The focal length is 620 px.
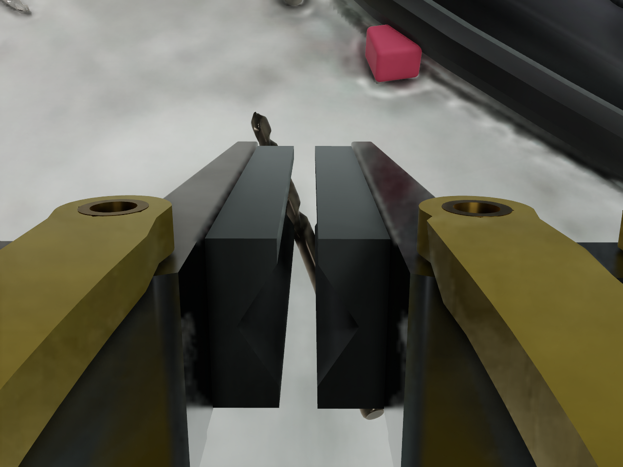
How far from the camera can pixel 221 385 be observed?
70 millimetres

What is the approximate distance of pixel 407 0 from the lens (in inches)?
9.33

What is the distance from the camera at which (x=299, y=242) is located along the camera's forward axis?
0.132 m

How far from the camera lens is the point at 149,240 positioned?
48 mm

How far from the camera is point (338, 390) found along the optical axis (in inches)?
2.75

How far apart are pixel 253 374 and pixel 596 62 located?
0.188 meters

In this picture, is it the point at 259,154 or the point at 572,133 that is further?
the point at 572,133

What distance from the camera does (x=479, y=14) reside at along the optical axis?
0.238 metres

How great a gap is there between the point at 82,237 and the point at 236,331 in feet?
0.085

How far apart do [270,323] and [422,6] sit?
187 mm

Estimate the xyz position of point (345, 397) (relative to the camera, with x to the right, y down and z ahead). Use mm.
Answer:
(4, 18, 70)

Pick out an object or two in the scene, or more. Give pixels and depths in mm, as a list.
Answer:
- small red cap [381,40]: 241 mm

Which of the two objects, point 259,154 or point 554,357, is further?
point 259,154

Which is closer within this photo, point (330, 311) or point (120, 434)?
point (120, 434)

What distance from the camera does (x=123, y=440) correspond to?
5.5 centimetres

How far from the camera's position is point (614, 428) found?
0.023 meters

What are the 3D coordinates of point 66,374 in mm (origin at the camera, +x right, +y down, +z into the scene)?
(-13, 7, 32)

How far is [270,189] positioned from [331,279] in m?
0.026
